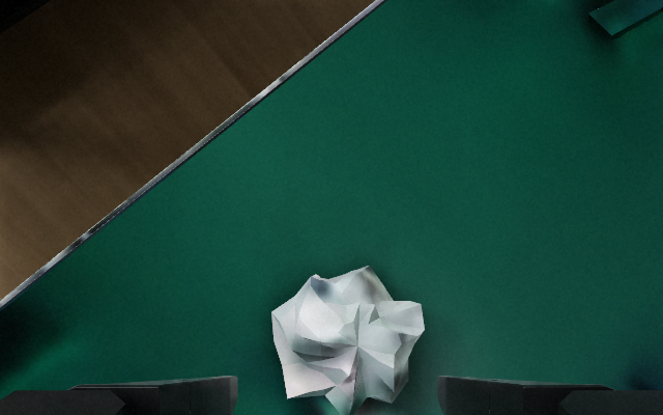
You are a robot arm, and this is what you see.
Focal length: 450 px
Which has the lower depth value, the crumpled paper at [353, 359] or the spot at pixel [526, 409]? The spot at pixel [526, 409]
Is the spot at pixel [59, 223] in front of the spot at pixel [228, 186], as seen from the camera? No
Tell me the distance from the viewpoint to the spot at pixel [287, 131]. 11 inches
How far is the spot at pixel [224, 310] from me, looking through this camera? 10 inches
So how far away from us is the spot at pixel [156, 169] in this picture? 36 inches
